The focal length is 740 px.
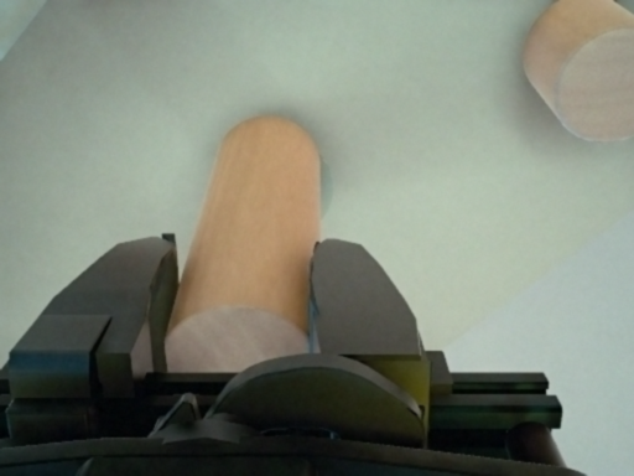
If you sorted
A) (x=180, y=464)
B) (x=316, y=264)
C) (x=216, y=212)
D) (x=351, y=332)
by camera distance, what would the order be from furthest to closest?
(x=216, y=212) → (x=316, y=264) → (x=351, y=332) → (x=180, y=464)

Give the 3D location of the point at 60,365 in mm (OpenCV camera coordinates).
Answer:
(-36, 18, 103)

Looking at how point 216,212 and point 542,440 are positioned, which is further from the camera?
point 216,212

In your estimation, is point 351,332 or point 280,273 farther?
point 280,273

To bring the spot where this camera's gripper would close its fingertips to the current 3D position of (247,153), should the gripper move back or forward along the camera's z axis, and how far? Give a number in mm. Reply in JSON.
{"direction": "forward", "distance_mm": 27}

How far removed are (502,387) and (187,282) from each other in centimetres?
6.1

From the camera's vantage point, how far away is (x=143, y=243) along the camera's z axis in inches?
5.54

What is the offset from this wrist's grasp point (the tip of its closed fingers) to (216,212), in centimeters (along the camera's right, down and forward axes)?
(-0.8, -1.8, 0.5)

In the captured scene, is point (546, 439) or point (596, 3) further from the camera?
point (596, 3)

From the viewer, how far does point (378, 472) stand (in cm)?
8.9

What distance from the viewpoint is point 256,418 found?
3.82 inches

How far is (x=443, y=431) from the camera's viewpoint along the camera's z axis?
11.1 cm

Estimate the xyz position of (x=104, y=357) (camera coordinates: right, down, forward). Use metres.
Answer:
(-0.031, 0.017, 0.106)

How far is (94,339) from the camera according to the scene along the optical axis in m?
0.106

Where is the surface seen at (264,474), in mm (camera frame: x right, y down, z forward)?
(-6, 27, 85)

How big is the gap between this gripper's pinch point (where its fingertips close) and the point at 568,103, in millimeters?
86

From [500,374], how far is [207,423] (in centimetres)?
4.8

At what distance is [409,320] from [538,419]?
2.3cm

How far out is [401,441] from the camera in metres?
0.097

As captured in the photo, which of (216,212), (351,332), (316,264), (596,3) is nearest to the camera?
(351,332)

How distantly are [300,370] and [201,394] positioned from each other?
2.6 centimetres

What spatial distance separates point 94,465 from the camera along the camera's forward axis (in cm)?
8.6

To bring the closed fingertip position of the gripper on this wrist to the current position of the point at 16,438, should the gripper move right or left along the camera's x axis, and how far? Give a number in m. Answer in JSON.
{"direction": "left", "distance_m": 0.028}

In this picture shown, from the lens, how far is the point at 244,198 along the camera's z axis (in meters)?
0.159

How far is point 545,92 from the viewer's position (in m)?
0.179
